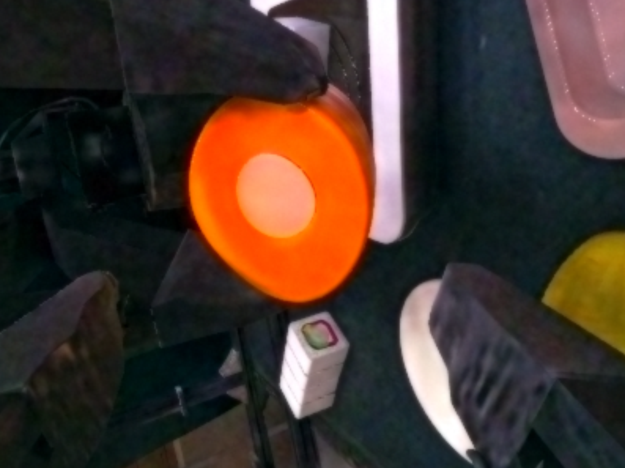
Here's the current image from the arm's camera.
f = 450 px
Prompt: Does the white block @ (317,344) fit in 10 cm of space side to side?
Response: yes

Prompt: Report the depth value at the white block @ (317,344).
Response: 35.4 cm

